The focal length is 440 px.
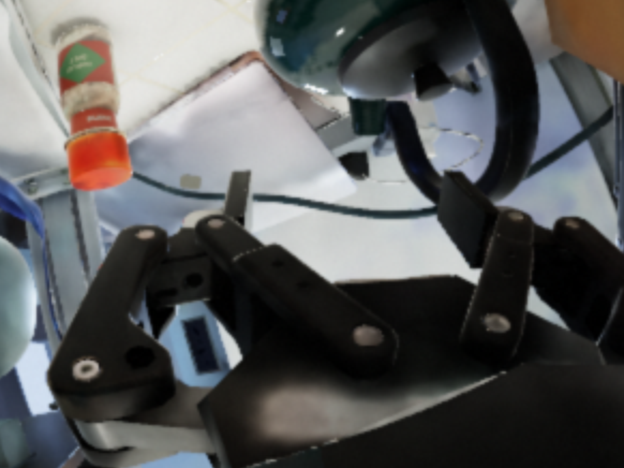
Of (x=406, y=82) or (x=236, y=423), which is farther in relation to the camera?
(x=406, y=82)

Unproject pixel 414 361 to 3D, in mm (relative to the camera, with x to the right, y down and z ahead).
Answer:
(19, 24, 80)

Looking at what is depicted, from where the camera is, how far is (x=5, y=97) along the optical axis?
0.760ft

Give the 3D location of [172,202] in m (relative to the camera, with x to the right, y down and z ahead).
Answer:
(-0.181, -0.038, 0.556)

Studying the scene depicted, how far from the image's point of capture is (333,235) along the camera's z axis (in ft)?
2.632

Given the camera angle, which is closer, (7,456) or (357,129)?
(7,456)

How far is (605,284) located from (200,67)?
370 mm

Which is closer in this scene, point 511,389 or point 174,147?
point 511,389

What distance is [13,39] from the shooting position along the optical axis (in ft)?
0.648

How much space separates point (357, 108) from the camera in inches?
13.64

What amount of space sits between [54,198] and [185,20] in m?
0.231

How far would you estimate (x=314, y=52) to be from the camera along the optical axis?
254 millimetres

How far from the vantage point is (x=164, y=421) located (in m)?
0.072

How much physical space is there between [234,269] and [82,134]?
0.206 meters

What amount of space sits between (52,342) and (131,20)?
0.304 meters

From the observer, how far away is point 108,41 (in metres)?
0.272

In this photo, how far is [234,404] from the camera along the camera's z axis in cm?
7.1
